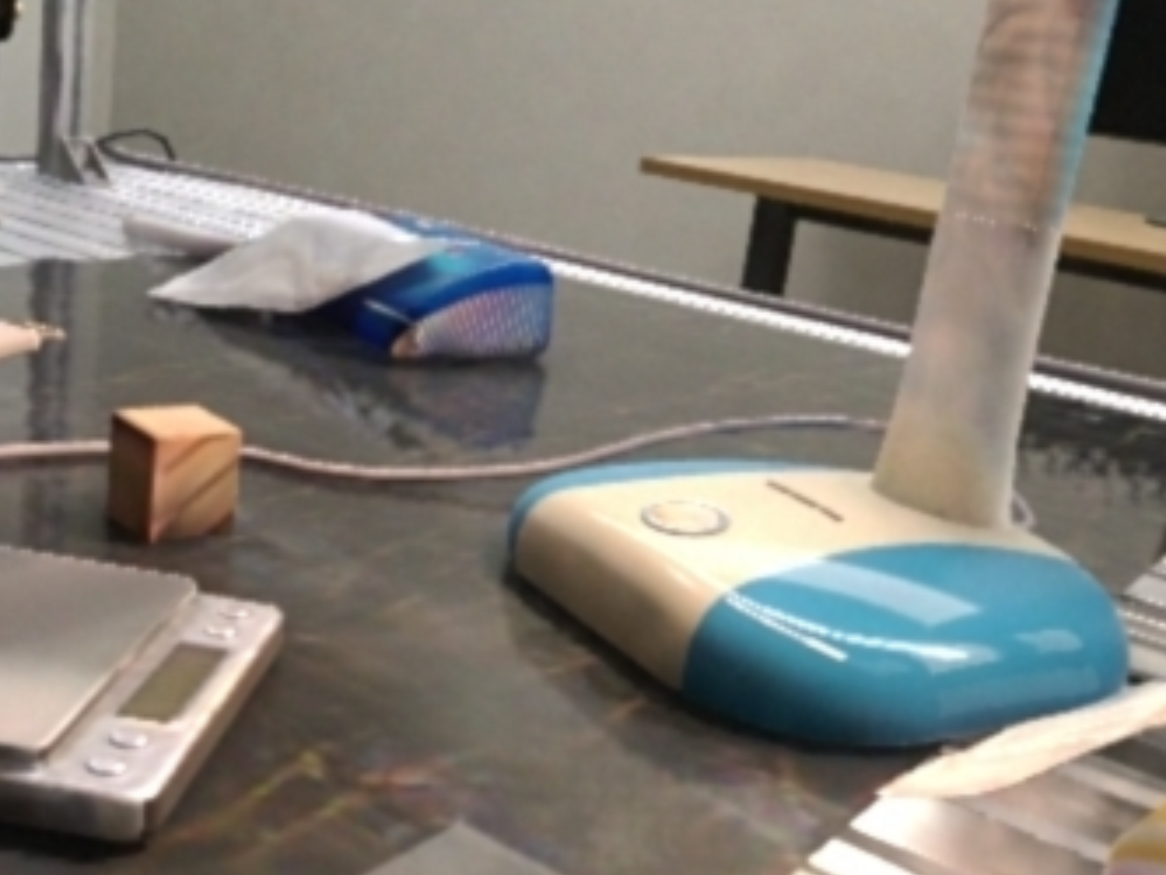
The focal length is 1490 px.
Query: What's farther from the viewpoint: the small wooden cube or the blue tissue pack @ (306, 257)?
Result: blue tissue pack
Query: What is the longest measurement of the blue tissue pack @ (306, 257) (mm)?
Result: 177
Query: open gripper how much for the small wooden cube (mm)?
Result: 40
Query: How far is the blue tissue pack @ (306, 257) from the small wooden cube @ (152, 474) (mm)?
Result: 343
